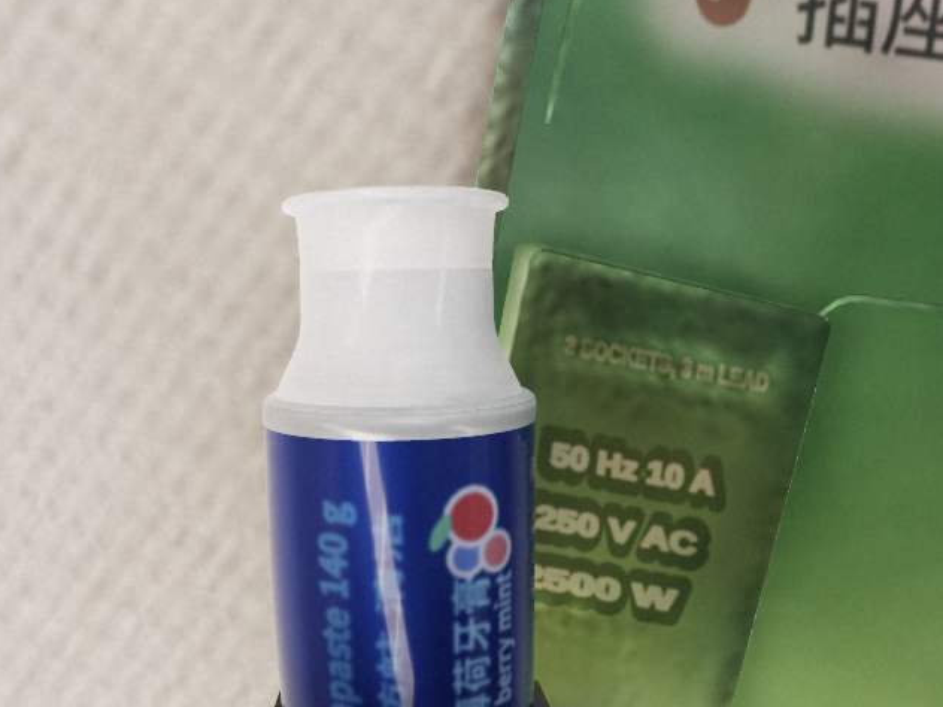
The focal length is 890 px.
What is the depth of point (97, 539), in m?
0.24
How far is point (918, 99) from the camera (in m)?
0.20
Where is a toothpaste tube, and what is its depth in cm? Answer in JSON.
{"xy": [399, 661], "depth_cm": 11.2}
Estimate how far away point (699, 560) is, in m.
0.19
